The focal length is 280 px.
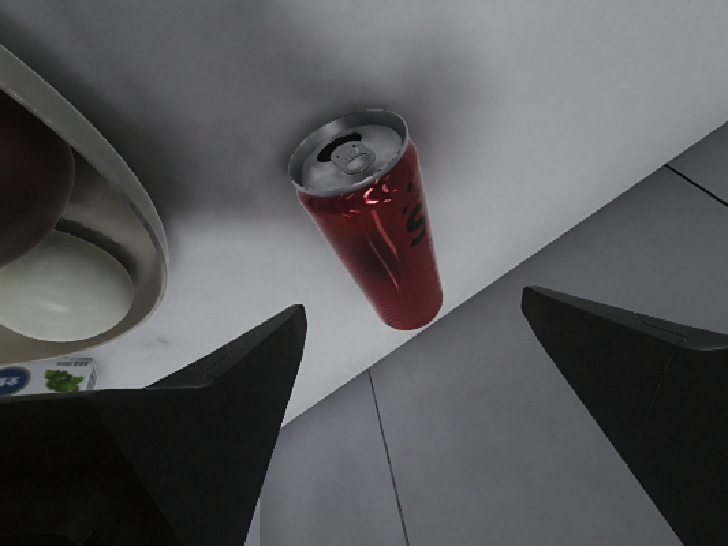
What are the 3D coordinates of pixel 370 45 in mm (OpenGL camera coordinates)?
(3, 95, -116)

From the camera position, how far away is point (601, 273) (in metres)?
0.234

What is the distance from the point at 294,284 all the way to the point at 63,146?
0.146 meters

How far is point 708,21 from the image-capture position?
0.441 feet

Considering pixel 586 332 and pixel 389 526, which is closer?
pixel 586 332

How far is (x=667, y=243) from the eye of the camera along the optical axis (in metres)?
0.206

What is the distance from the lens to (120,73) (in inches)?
4.26

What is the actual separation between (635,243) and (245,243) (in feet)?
1.004

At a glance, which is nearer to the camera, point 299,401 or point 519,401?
point 519,401

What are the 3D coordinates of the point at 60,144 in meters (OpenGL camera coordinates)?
(-0.104, 0.044, -0.100)

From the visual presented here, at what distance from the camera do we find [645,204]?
22.2 centimetres

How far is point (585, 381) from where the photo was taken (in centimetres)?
7.8

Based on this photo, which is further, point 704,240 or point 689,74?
point 704,240

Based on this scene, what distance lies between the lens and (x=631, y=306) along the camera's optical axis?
21.4cm

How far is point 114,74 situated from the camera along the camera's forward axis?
108 mm

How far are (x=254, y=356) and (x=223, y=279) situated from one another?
0.152 meters

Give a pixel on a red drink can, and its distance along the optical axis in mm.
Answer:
(364,223), 115 mm

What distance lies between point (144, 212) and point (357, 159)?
0.296 feet
